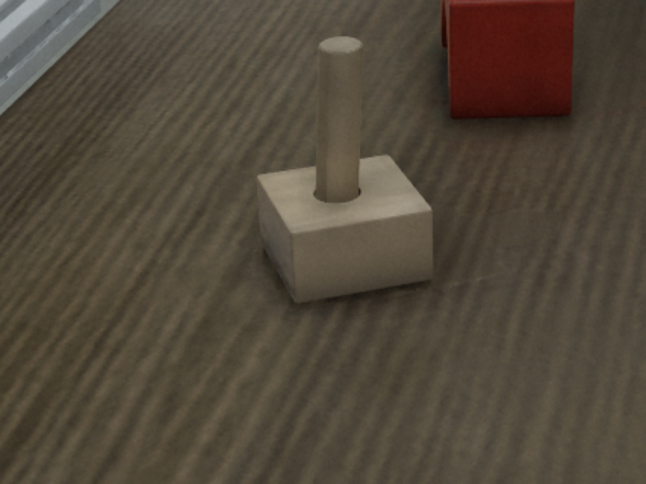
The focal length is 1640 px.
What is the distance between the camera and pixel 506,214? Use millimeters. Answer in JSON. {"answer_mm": 367}
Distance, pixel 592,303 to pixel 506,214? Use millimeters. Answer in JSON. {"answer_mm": 43}
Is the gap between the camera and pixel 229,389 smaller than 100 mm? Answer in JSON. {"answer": false}
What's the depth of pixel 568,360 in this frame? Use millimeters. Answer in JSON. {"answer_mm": 312}
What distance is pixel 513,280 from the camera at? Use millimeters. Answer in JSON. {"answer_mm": 340}
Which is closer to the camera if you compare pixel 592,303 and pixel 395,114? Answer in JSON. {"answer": "pixel 592,303"}
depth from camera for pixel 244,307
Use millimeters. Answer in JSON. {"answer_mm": 335}
